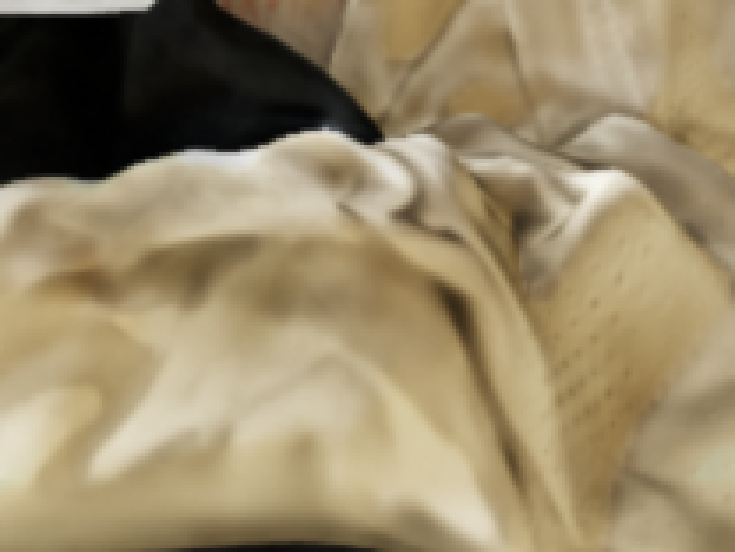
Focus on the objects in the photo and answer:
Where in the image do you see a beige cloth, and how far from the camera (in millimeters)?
[595,69], 1142 millimeters

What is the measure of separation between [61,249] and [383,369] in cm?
6.5

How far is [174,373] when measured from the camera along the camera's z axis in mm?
1069

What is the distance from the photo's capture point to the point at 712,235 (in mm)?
1120

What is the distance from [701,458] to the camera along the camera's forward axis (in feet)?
3.603

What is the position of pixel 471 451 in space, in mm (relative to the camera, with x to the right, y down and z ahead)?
(20, 33, 1071)

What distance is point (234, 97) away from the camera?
108.5cm

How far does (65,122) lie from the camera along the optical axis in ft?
3.561

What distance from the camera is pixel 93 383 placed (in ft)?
3.506

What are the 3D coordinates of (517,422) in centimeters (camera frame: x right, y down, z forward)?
(2.8, 2.8, 107.7)

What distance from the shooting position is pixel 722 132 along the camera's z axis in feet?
3.795

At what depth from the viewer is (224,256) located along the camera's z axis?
3.489 feet
